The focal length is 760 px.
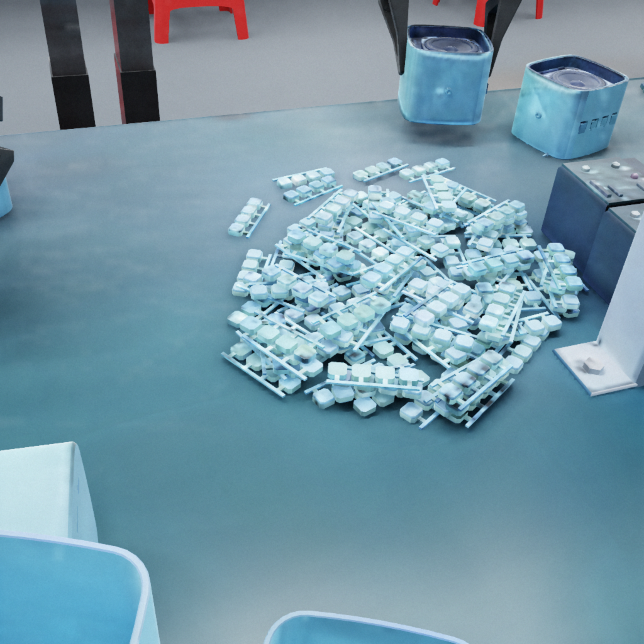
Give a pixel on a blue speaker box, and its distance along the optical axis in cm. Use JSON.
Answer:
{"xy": [454, 67], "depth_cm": 64.1}

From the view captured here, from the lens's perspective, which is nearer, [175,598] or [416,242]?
[175,598]

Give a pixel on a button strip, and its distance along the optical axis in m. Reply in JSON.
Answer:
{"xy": [255, 205], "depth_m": 0.582}

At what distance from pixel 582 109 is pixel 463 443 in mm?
375

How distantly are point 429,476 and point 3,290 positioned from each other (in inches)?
11.70

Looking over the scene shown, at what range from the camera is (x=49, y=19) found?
1011 millimetres

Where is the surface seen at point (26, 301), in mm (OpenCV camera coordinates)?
(-188, -13, 483)

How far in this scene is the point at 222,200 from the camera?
1.947 feet

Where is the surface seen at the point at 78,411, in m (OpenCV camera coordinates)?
(-0.132, 0.049, 0.411)

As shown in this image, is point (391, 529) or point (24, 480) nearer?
point (24, 480)

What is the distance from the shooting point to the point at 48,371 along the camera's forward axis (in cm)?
43.4

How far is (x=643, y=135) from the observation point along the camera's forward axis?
2.391 feet

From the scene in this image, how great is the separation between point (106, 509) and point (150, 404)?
0.071 metres

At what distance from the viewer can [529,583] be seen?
343 mm

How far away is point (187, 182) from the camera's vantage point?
0.612m

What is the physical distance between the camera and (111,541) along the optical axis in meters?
0.349

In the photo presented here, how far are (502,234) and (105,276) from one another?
0.945ft

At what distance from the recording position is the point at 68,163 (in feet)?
2.055

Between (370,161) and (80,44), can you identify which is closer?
(370,161)
